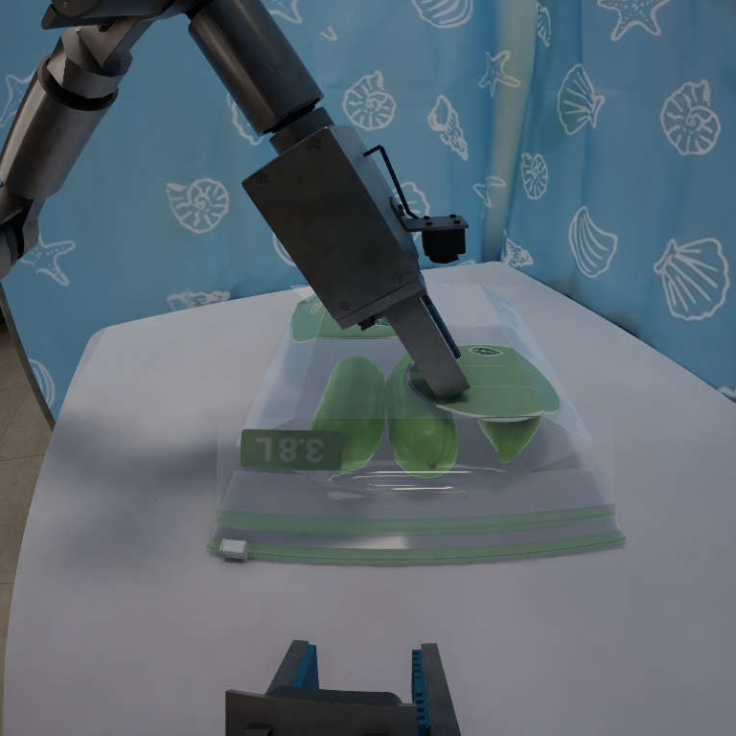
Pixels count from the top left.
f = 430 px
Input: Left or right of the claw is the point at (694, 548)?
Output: Right.
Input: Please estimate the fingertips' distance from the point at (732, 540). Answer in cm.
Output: About 27.0 centimetres.
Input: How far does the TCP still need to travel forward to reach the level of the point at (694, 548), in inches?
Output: About 3.7 inches.
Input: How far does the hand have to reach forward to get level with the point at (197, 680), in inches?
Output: About 1.4 inches.
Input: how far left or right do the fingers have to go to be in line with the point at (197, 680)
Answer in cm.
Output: Left by 8.8 centimetres.
